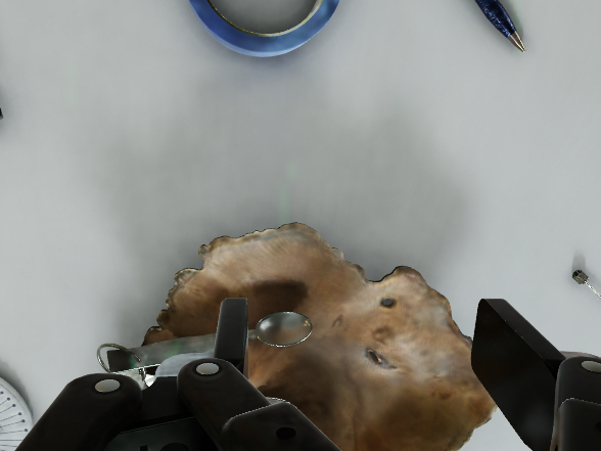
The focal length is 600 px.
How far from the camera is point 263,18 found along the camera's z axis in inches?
14.61

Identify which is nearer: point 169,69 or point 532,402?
point 532,402

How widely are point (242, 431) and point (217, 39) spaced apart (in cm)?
30.8

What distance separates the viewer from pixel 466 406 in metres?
0.39

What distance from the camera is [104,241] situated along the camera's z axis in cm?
38.0

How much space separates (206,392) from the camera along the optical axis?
0.11 meters

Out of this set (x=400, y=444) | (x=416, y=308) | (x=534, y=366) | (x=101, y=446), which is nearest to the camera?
(x=101, y=446)

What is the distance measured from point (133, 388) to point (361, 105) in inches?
12.15

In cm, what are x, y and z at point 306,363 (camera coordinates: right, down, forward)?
(0.4, 9.2, 39.7)

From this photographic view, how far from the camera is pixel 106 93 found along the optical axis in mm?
365

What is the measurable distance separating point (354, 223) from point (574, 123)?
0.533ft

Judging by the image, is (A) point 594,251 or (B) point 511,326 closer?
(B) point 511,326

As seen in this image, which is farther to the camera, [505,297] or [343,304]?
[505,297]

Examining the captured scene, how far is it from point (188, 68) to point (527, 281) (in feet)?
0.89

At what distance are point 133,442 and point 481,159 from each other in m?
0.35

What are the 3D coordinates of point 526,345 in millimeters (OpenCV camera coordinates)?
(51, 27, 136)

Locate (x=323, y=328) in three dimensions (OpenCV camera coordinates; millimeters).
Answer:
(15, 67, 386)

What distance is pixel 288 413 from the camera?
3.70 inches

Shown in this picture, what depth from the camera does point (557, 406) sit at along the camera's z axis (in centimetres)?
10.9

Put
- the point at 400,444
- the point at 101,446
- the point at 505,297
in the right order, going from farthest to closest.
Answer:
the point at 505,297
the point at 400,444
the point at 101,446

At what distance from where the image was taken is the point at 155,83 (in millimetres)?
368

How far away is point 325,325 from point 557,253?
0.18 metres

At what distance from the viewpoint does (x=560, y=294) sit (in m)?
0.43
